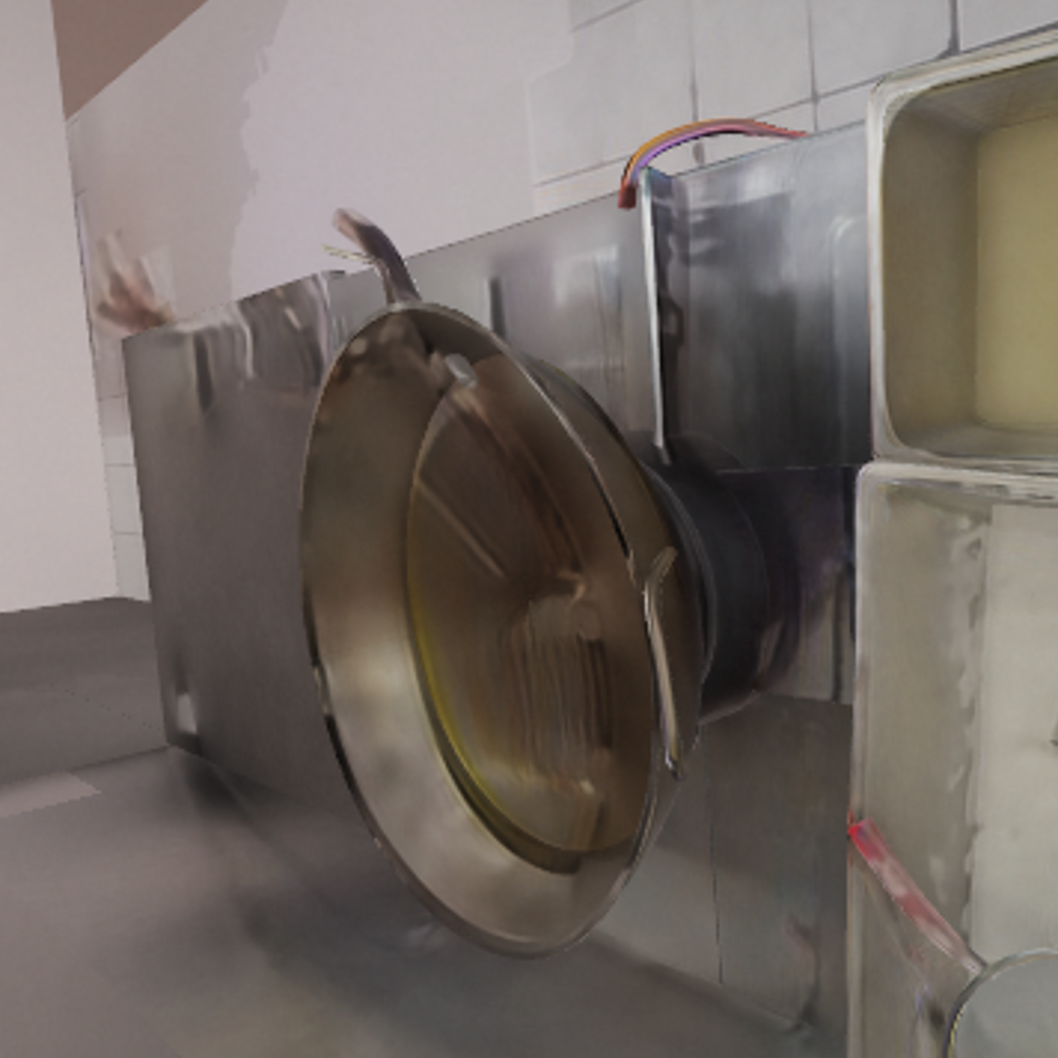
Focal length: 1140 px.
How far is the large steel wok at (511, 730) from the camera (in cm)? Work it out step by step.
Real span ≈ 53.0 cm
Endpoints: (474, 321), (532, 959)
Span in the image = sqrt((532 - 474)^2 + (959 - 321)^2) = 641 px
Depth = focal length * real span / span in the image = 1140 * 53.0 / 641 = 94.3 cm
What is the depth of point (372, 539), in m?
1.114
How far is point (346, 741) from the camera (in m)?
1.092
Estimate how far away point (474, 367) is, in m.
1.005
